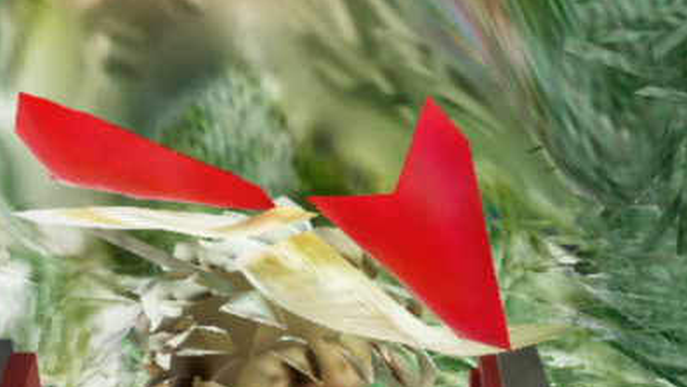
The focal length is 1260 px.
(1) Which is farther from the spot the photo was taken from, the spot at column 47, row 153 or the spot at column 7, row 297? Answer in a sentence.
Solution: In terms of distance to the camera, between the spot at column 47, row 153 and the spot at column 7, row 297 the larger belongs to the spot at column 7, row 297.
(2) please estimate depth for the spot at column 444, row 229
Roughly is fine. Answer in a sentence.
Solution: The distance between the lens and the spot at column 444, row 229 is 11 cm.
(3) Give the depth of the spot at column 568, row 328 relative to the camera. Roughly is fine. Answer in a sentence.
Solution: Measured from the camera, the spot at column 568, row 328 is 14 cm away.
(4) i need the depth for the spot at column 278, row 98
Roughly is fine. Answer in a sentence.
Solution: The depth of the spot at column 278, row 98 is 16 cm.
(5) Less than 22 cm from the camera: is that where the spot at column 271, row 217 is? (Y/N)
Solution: Y
